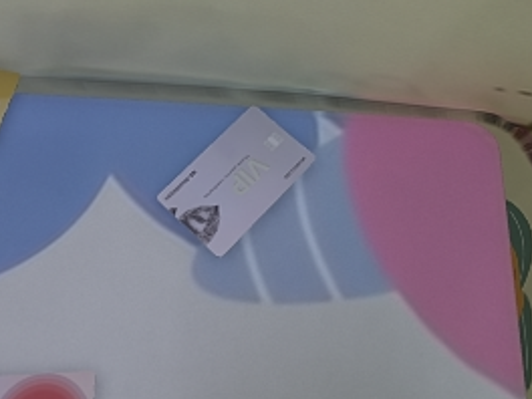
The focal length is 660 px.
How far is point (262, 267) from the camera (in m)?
0.382
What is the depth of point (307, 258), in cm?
38.4
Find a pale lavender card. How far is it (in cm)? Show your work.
Position in the image: (208, 194)
Opposite edges: (187, 228), (284, 131)
Size in pixels = √((284 − 187)² + (228 − 131)²) = 137 px
Actual size ≈ 8.5 cm
Distance from the camera = focal length × actual size / size in pixels = 660 × 8.5 / 137 = 40.9 cm
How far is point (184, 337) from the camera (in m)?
0.366
